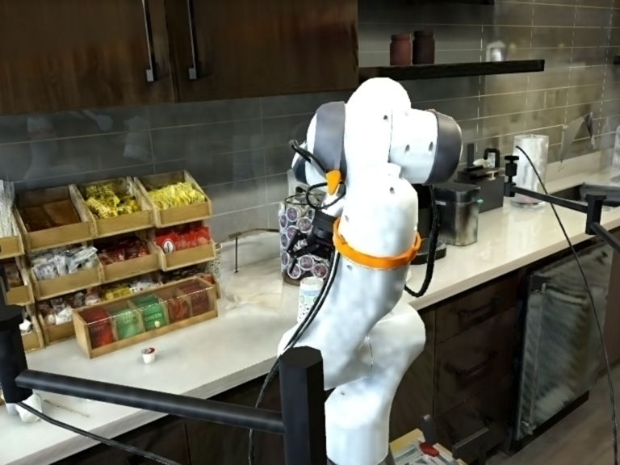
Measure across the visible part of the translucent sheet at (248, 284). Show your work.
Physical size ≈ 18.3 cm
Endpoints: (227, 284), (282, 285)
Size in pixels = √((282 - 227)² + (285 - 284)²) = 55 px
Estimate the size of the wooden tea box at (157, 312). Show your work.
Physical size ≈ 37.2 cm
Endpoints: (75, 336), (216, 296)
Size in pixels = √((216 - 75)² + (336 - 296)²) = 147 px
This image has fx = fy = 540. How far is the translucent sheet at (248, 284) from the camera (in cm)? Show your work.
Distance = focal length · physical size / size in pixels = 540 · 18.3 / 55 = 179.7 cm
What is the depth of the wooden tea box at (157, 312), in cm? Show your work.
Distance = focal length · physical size / size in pixels = 540 · 37.2 / 147 = 136.7 cm
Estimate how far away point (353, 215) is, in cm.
71.2
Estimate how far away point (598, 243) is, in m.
2.243
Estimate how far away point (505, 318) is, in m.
1.978
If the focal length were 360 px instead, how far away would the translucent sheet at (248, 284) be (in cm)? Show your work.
Distance = focal length · physical size / size in pixels = 360 · 18.3 / 55 = 119.8 cm
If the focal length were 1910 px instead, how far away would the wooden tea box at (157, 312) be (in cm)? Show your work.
Distance = focal length · physical size / size in pixels = 1910 · 37.2 / 147 = 483.3 cm
